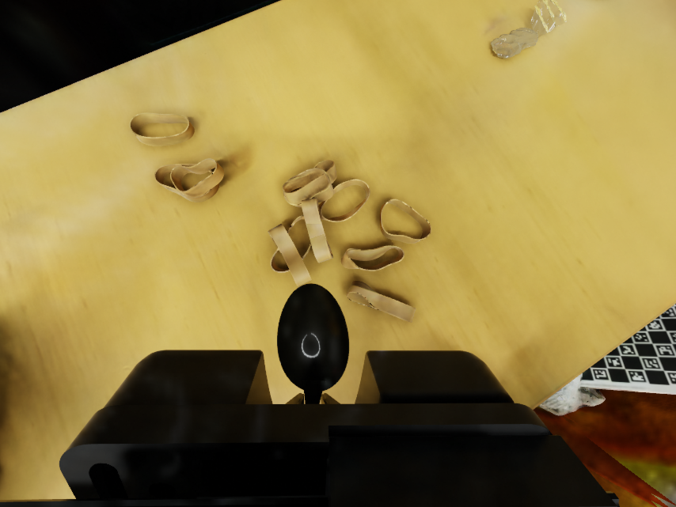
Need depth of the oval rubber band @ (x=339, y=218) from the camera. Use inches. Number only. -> 9.8
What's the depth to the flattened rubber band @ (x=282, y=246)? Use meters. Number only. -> 0.227
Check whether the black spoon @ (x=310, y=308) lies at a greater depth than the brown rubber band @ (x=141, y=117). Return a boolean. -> False
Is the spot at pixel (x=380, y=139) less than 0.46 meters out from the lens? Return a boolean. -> True
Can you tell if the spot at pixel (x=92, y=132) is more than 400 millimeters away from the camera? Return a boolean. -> False
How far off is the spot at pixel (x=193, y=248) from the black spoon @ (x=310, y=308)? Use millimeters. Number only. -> 151
